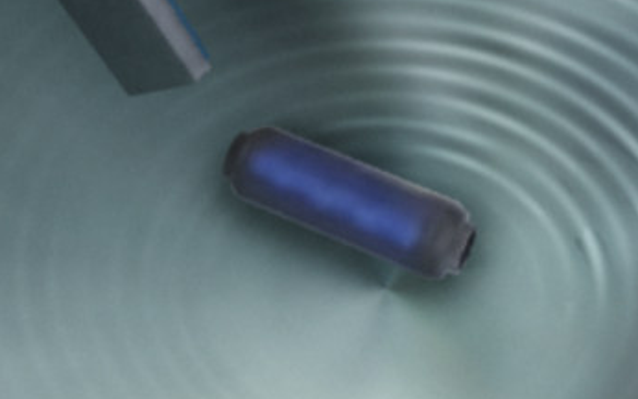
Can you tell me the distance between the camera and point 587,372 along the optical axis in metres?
0.29

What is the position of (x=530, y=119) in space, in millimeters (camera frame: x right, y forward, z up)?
(60, 343, 23)

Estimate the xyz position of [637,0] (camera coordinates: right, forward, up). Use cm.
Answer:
(9.1, 34.4, 5.6)

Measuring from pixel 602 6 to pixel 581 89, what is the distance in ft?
0.09

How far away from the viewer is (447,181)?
13.43 inches

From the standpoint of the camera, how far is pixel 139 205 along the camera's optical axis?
0.32 m

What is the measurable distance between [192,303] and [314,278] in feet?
0.11

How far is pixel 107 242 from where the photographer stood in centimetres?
31.0

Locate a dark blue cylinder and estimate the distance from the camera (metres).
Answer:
(303, 181), 0.314 metres

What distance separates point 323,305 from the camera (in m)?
0.32

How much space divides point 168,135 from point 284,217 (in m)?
0.04

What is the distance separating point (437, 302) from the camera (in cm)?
31.7

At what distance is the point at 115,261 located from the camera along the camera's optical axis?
307 millimetres

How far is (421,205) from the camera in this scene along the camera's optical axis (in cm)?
30.7
